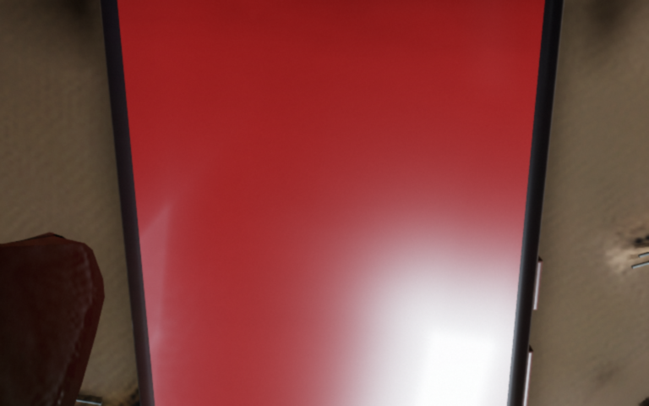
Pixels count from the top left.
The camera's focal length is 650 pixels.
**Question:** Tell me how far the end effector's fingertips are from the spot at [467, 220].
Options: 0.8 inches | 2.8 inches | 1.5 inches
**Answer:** 1.5 inches

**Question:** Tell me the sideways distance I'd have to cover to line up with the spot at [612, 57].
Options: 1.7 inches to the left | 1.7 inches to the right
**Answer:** 1.7 inches to the right

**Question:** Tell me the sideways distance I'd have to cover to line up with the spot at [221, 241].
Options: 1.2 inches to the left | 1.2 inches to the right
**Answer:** 1.2 inches to the left

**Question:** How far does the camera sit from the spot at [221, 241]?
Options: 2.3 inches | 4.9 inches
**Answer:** 4.9 inches

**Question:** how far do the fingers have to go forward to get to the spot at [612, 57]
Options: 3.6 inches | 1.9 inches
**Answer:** 1.9 inches

